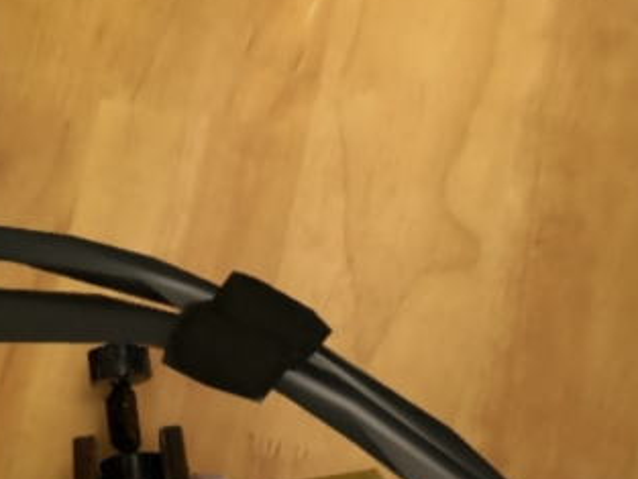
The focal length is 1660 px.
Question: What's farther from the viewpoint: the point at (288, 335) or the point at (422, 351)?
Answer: The point at (422, 351)

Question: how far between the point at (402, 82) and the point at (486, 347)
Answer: 4.1 inches

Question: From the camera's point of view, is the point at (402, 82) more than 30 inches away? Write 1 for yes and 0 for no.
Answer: 0

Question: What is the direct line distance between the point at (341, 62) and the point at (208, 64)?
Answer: 2.0 inches

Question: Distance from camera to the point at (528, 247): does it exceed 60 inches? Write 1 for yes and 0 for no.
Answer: 0

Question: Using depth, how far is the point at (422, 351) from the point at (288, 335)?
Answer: 15.0 inches

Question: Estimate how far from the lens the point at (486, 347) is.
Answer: 23.7 inches

